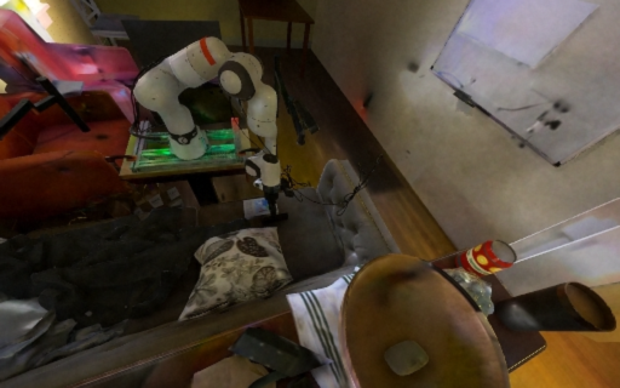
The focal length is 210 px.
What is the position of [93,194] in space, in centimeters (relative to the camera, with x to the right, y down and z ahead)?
(-126.3, 0.4, 121.7)

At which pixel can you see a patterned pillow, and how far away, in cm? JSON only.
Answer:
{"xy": [250, 273], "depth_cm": 83.2}

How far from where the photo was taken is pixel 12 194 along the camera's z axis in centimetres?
104.1

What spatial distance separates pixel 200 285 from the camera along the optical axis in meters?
0.765

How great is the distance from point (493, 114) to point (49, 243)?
101.55 inches

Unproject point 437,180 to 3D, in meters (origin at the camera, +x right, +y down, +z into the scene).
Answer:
(1.206, -0.131, 1.967)

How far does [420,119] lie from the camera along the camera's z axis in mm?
2030

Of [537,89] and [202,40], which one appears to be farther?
[537,89]

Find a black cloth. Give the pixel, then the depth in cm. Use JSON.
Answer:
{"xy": [128, 272], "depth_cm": 93.9}

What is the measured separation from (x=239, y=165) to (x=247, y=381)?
92.8 centimetres

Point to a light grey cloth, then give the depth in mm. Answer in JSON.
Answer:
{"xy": [19, 338], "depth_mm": 682}

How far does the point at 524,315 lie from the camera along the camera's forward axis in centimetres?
45.3

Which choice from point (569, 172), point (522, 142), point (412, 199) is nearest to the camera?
point (569, 172)

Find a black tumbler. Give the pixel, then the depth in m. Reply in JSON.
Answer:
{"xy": [595, 314], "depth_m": 0.389}

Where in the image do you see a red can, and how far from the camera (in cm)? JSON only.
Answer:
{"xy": [481, 261], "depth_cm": 50.1}

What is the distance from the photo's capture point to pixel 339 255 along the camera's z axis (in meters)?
1.203

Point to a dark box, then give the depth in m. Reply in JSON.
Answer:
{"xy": [286, 357], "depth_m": 0.364}

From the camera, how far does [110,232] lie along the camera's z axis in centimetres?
103.3

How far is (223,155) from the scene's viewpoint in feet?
3.535

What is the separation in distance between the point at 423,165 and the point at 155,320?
2316 mm

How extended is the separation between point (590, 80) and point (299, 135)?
1.512 m

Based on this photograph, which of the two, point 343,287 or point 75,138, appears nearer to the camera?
point 343,287

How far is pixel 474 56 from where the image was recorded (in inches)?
59.54
